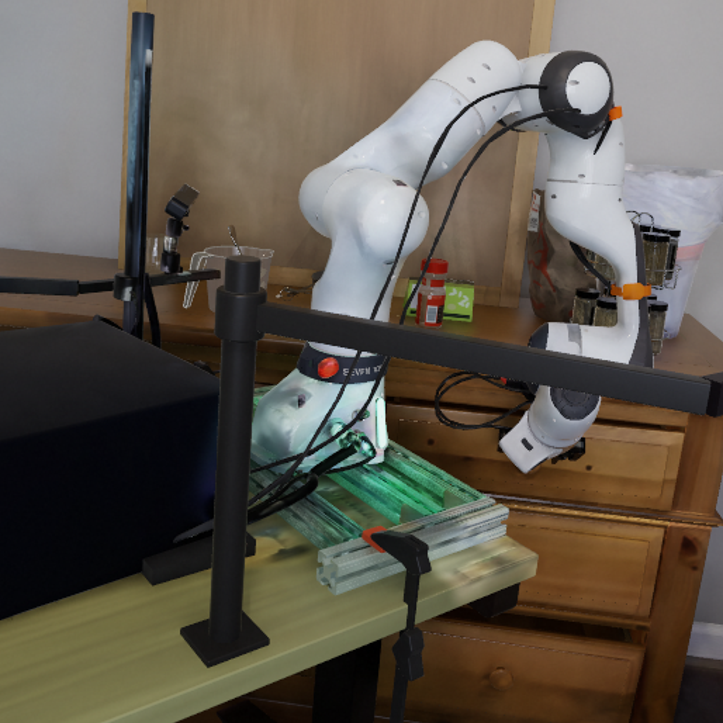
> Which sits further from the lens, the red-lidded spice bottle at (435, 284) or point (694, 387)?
the red-lidded spice bottle at (435, 284)
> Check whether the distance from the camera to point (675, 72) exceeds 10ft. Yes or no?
no
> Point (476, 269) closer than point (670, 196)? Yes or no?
no
